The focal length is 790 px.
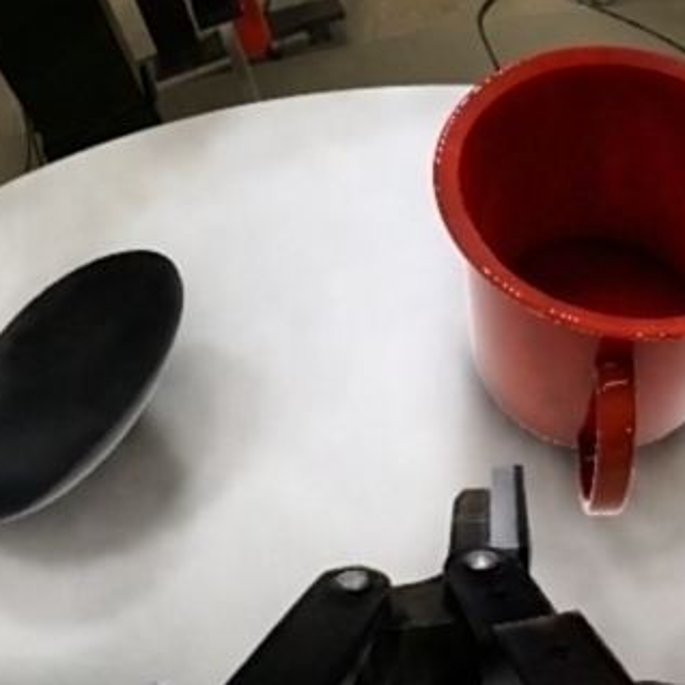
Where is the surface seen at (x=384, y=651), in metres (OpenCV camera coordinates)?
(0.005, 0.044, 0.108)

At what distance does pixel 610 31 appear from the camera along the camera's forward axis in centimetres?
133.8

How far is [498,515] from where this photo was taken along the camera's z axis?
13.3 cm

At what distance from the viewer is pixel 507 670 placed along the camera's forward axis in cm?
8.5

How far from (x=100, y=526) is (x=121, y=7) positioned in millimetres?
1637

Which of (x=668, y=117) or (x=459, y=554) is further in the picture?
(x=668, y=117)

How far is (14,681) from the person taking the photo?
0.22 metres

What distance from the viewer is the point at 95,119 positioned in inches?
18.22

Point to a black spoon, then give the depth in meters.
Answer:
[22, 401], 0.263 meters

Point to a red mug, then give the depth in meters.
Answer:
(569, 210), 0.247 meters

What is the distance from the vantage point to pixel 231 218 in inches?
11.54

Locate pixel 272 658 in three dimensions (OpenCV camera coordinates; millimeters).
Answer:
(-10, 40, 96)

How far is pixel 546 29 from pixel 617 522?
1341mm

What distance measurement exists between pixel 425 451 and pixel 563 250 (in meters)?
0.08

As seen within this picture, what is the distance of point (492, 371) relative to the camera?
0.728ft

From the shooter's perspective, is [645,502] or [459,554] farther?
[645,502]

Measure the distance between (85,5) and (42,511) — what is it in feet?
0.93

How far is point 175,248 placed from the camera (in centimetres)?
29.1
